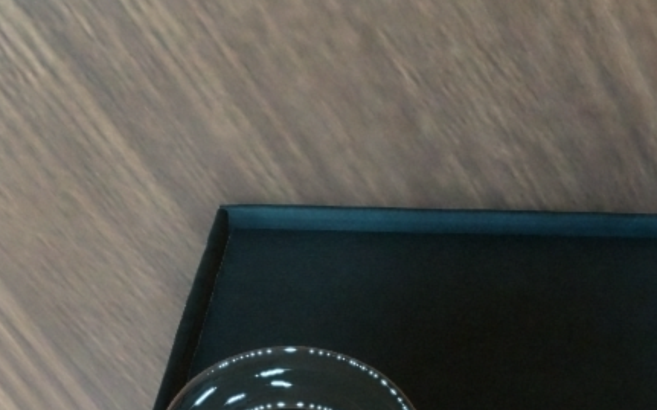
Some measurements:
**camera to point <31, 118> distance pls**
6.9 in

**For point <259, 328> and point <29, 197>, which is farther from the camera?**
point <29, 197>

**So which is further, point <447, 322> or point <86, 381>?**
point <86, 381>

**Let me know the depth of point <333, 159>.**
7.0 in

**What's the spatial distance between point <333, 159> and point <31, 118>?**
2.1 in

